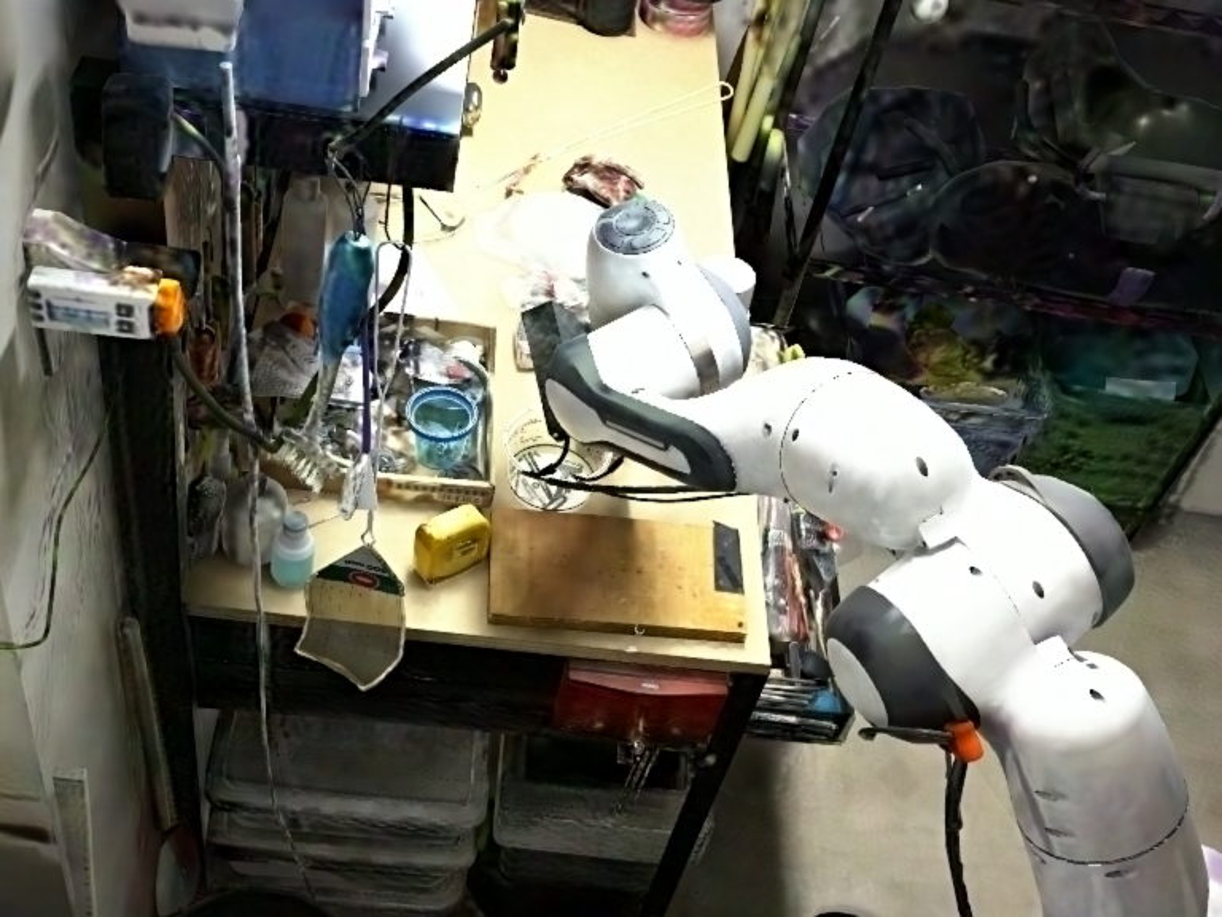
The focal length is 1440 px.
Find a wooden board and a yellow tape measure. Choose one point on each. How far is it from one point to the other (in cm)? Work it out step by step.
Wooden board: at (538, 562), depth ≈ 147.3 cm
Yellow tape measure: at (443, 553), depth ≈ 142.0 cm
Difference across the image ≈ 9.2 cm
Depth difference = 147.3 − 142.0 = 5.3 cm
Total distance = √(difference across the image² + depth difference²) = √(9.2² + 5.3²) = 10.6 cm
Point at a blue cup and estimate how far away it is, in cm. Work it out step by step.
Position in the image: (449, 429)
Edges: (441, 387), (441, 469)
Size in pixels = 469 − 387 = 82 px
Physical size ≈ 9.0 cm
Distance from the camera = focal length × physical size ÷ size in pixels = 1440 × 9.0 ÷ 82 = 158.0 cm
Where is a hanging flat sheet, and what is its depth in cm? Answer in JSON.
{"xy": [344, 640], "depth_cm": 138.0}
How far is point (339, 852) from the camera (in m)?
1.751
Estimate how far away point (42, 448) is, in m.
1.053
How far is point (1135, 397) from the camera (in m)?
2.690
